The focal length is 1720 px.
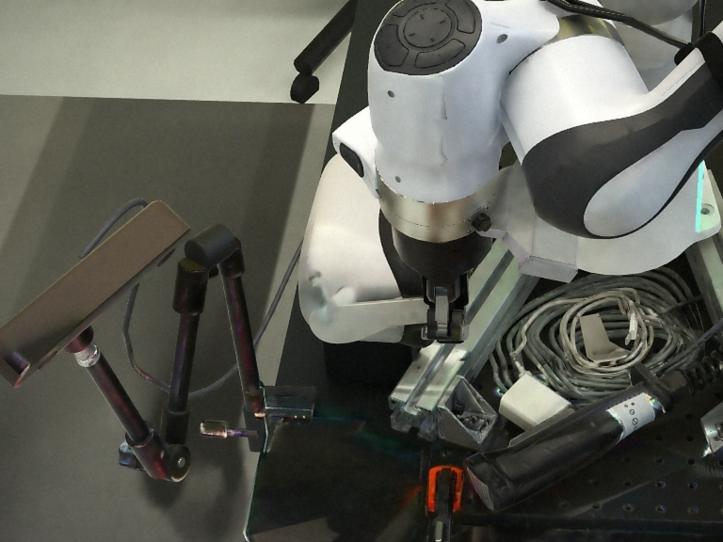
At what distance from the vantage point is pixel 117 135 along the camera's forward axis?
9.823 feet

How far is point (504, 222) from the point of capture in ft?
3.992

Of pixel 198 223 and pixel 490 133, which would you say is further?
pixel 198 223

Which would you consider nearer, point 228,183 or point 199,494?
point 199,494

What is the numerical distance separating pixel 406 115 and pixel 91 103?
2.037 metres

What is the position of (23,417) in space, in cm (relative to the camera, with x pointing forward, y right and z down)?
(251.8, -49.6, 21.4)

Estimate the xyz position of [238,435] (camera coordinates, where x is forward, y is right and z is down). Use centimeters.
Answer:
(149.8, -10.7, 14.3)

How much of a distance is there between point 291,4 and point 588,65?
2205 millimetres

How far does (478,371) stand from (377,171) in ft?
1.104

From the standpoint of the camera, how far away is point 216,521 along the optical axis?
92.62 inches

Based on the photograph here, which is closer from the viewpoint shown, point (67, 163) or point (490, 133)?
point (490, 133)

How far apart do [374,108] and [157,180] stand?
5.920 ft

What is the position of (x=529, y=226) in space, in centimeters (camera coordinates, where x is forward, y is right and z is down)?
(120.7, 11.8, -3.1)

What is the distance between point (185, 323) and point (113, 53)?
1.913 m

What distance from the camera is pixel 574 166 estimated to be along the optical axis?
1071 mm

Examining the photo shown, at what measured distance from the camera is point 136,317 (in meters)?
2.657

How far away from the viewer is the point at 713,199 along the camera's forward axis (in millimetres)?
1535

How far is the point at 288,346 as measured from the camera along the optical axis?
5.077 ft

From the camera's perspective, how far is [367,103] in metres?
1.810

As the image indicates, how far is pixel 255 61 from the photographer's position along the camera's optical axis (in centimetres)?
313.0

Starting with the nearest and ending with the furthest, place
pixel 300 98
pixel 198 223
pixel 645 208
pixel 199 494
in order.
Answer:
1. pixel 645 208
2. pixel 199 494
3. pixel 198 223
4. pixel 300 98

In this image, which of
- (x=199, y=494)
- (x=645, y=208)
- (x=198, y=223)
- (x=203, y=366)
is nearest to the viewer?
(x=645, y=208)

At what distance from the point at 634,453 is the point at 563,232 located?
0.276m
